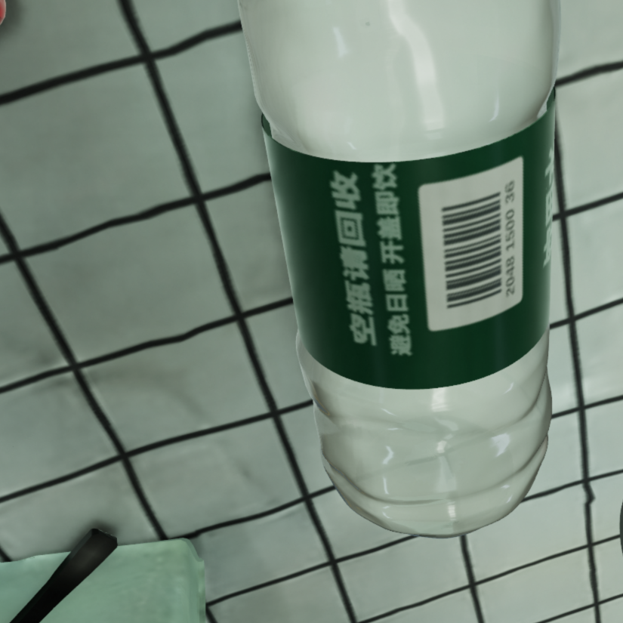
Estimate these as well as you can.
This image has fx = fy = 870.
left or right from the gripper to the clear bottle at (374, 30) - right
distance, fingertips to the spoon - 0.19 m
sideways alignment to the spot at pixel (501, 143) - 0.04 m right
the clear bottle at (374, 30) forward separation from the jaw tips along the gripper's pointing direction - 0.06 m
